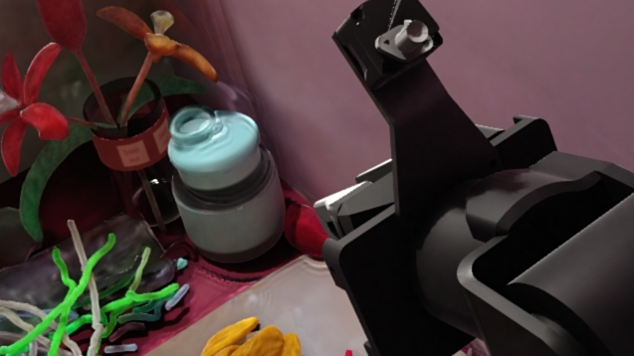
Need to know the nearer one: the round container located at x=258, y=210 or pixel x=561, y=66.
pixel x=561, y=66
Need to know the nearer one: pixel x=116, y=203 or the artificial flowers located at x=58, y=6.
artificial flowers located at x=58, y=6
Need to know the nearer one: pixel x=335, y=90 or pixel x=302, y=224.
pixel x=335, y=90
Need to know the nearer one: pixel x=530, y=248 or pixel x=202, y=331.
pixel x=530, y=248
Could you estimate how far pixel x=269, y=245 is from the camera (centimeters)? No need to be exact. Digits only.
77
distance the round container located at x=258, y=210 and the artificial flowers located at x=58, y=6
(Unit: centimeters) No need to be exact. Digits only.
20
